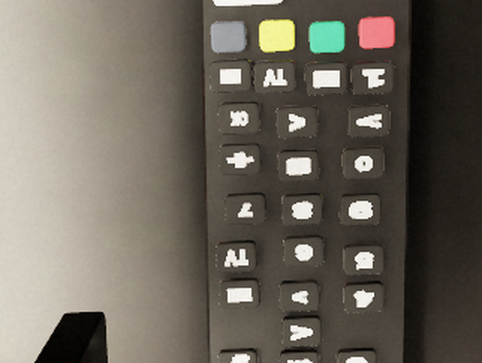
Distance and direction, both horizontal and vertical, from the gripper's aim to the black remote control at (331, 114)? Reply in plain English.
Just 6 millimeters right and 40 millimeters up.

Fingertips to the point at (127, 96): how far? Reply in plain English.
Around 68 millimeters, I'd say.

